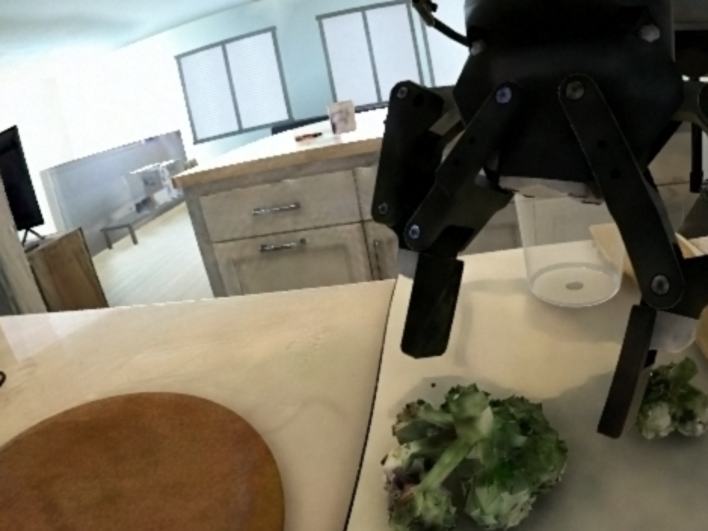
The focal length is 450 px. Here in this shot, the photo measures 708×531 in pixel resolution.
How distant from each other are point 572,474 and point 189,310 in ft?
0.969

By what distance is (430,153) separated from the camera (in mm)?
182

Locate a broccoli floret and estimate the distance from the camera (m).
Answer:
(500, 442), 0.123 m

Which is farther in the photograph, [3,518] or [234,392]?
[234,392]

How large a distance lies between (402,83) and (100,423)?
0.224 m

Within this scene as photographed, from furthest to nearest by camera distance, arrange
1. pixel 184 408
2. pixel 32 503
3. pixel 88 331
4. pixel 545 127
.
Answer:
pixel 88 331 → pixel 184 408 → pixel 32 503 → pixel 545 127

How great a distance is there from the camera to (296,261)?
143.1 centimetres

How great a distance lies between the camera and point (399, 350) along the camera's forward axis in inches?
8.75

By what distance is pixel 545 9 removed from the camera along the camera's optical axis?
0.367ft

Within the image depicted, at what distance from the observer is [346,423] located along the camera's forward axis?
0.634 feet

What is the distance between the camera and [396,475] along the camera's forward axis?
125 mm

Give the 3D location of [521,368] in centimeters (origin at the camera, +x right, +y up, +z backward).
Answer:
(7.4, -4.6, -18.8)

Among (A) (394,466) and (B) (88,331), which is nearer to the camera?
(A) (394,466)

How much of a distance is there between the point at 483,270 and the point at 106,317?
12.27 inches

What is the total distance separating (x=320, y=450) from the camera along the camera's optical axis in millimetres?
179

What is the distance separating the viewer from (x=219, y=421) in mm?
200

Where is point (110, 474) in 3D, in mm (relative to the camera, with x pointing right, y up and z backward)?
(-109, -95, -170)

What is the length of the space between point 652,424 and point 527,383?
60 millimetres
